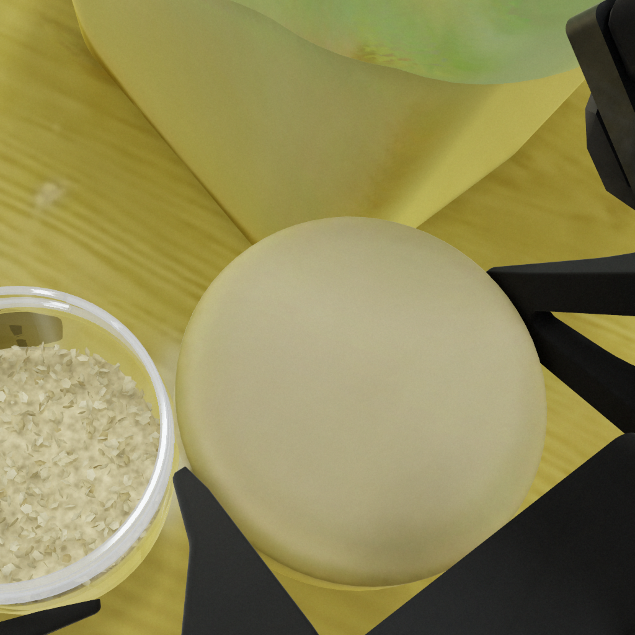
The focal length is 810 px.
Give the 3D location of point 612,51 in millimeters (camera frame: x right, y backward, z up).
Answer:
(21, -57, 19)

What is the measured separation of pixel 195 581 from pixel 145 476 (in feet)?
0.452

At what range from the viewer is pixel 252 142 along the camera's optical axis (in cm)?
27.4

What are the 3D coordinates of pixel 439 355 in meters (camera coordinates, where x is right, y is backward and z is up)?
(0.027, -0.179, -0.008)

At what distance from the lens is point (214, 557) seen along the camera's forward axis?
124 millimetres

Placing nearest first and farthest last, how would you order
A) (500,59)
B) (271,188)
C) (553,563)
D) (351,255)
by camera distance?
1. (553,563)
2. (500,59)
3. (351,255)
4. (271,188)

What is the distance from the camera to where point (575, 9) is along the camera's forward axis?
14.3 cm

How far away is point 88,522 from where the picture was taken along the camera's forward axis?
0.244 meters

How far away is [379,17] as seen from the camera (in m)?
0.154

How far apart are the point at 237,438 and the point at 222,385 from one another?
0.012 meters

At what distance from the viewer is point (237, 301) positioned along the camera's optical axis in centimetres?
17.6

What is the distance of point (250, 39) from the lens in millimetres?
224

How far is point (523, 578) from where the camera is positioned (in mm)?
97

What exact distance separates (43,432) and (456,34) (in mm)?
174

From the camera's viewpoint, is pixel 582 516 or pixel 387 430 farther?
pixel 387 430

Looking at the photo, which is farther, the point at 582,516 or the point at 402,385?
the point at 402,385

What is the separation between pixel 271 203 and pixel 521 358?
5.69 inches
